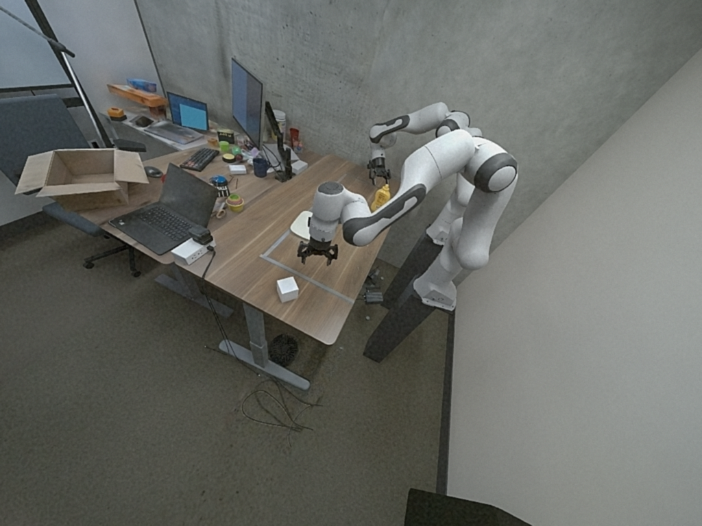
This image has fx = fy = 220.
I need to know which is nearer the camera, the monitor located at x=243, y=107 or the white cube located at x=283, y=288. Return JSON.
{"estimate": "white cube"}

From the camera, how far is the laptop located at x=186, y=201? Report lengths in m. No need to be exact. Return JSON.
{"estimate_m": 1.1}

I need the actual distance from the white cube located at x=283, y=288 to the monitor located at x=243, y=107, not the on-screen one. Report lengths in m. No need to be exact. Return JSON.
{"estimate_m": 1.5}

